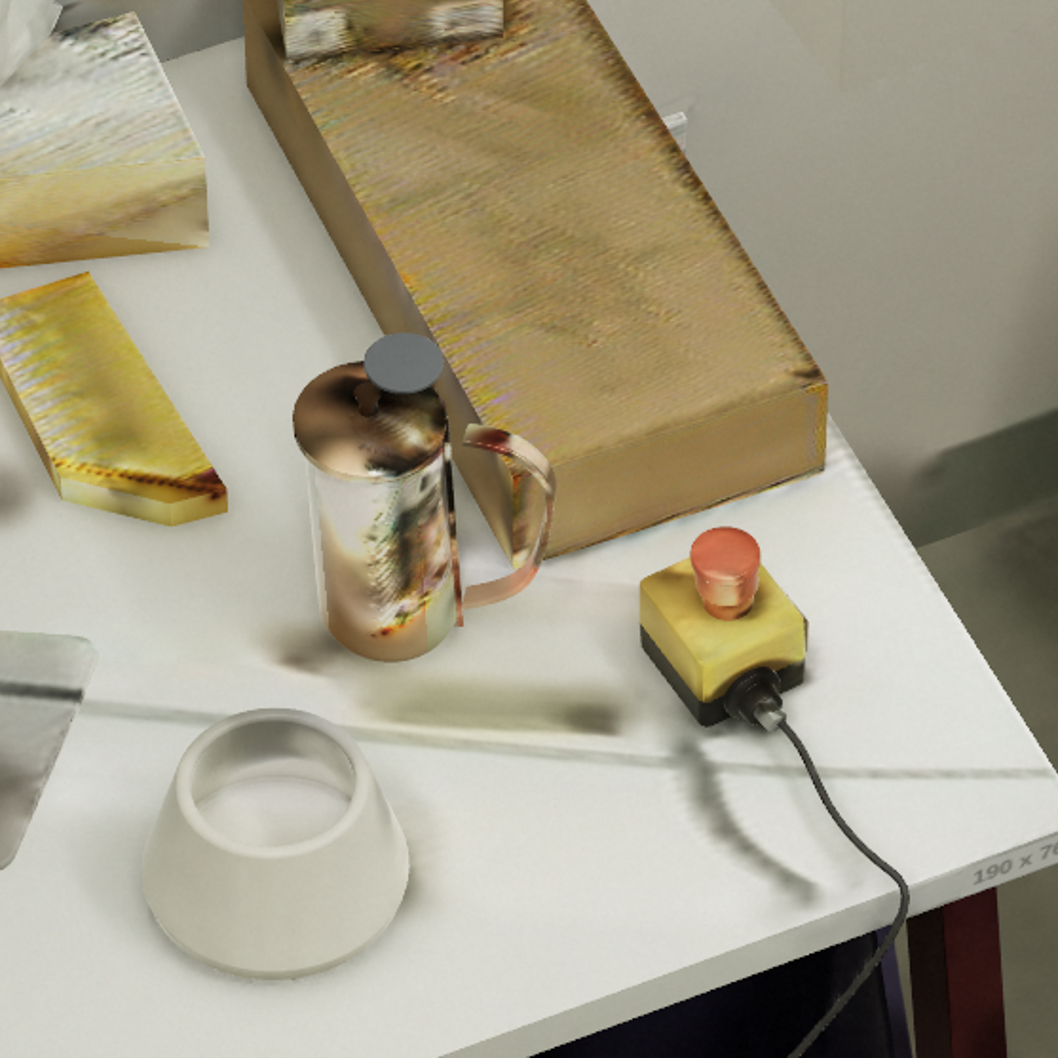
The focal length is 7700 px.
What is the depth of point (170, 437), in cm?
443.5
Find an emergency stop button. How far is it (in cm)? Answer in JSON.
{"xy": [734, 631], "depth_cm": 429.2}
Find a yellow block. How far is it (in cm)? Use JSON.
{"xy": [84, 348], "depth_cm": 448.2}
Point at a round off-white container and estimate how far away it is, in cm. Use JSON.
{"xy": [278, 840], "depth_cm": 424.1}
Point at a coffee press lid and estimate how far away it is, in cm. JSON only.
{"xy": [396, 432], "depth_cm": 424.2}
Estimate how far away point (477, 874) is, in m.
4.241
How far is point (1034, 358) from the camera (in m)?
5.321
